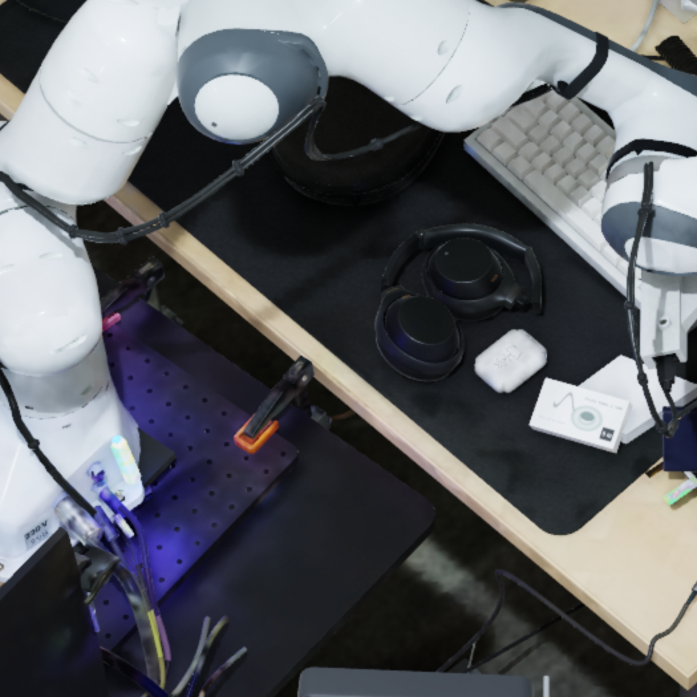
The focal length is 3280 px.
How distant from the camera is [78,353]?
9.261ft

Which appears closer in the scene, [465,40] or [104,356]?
[465,40]

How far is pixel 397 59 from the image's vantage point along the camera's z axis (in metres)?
2.649

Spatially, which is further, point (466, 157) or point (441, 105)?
point (466, 157)

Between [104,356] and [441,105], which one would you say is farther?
[104,356]

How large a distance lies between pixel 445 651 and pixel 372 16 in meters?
1.392

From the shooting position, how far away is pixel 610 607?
302.9 centimetres

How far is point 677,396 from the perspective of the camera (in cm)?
312.9

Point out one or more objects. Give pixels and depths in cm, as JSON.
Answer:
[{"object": "white rounded block", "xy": [510, 360], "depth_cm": 316.2}, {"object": "small white box", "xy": [578, 417], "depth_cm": 311.5}, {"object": "folded headphones", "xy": [467, 284], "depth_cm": 318.2}, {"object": "dark cable", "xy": [596, 640], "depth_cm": 302.8}]

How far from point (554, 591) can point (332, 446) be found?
78.8 centimetres

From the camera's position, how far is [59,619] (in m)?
2.681

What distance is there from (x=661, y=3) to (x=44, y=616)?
112.6 cm

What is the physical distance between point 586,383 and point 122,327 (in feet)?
1.571

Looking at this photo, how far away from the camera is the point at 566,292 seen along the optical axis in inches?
127.18

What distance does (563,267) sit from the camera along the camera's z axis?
3.248m

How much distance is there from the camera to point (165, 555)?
3.119 m

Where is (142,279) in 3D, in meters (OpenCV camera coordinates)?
(-0.205, -0.069, 3.268)

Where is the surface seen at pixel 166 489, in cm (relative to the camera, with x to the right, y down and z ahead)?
(-17.5, 13.6, 316.1)
